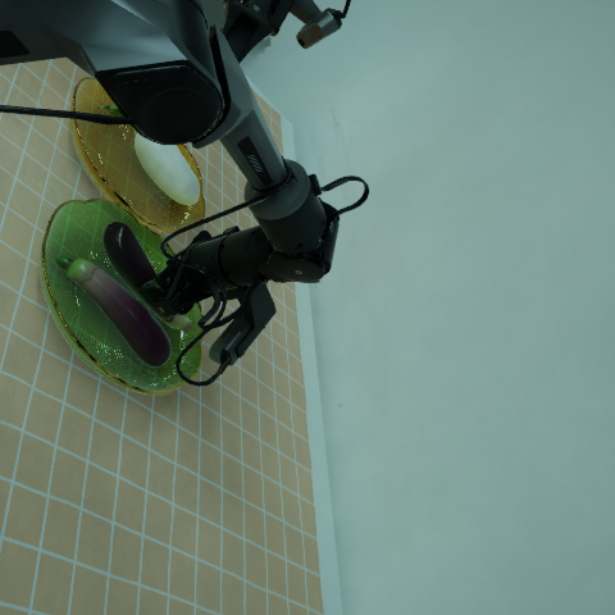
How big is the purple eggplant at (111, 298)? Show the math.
Real span ~ 15.2 cm
Opposite edges: (78, 259), (166, 361)
Span in the image = sqrt((166 - 78)**2 + (361 - 259)**2) = 135 px
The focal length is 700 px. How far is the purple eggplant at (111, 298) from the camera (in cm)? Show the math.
Depth = focal length * real span / span in the image = 700 * 15.2 / 135 = 78.8 cm
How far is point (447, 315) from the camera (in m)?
1.049
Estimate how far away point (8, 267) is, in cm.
73.0
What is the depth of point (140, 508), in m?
0.725
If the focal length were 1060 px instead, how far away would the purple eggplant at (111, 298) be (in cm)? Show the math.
Depth = focal length * real span / span in the image = 1060 * 15.2 / 135 = 119.3 cm
